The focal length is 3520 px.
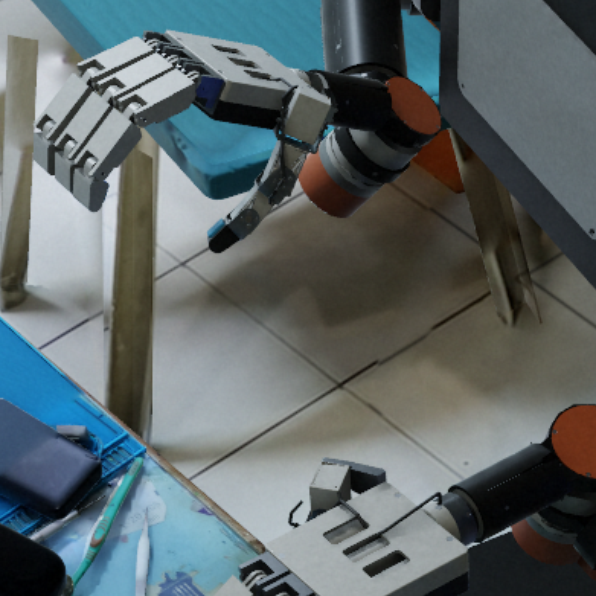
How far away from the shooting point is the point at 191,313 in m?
4.385

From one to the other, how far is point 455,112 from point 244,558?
423 mm

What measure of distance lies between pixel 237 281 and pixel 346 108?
1346mm

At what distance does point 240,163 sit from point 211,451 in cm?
45.8

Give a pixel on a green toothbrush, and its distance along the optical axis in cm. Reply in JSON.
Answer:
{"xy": [128, 476], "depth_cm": 293.2}

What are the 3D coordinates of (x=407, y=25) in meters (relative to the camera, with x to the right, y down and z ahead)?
(0.127, -0.315, 4.058)

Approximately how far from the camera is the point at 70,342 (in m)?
4.348

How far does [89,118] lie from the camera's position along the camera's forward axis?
295.1 cm

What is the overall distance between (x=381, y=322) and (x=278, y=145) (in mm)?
1383

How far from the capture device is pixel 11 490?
2906mm

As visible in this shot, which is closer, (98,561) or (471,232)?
(98,561)

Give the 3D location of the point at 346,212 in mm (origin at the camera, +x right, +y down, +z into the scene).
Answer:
(45, -78, 3226)

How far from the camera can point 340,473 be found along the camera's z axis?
2.599 metres

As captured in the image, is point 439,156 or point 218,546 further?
point 439,156

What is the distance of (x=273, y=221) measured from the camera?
4.514 m

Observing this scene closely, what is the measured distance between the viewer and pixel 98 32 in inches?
159.60

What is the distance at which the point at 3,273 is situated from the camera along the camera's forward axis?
4.411 metres
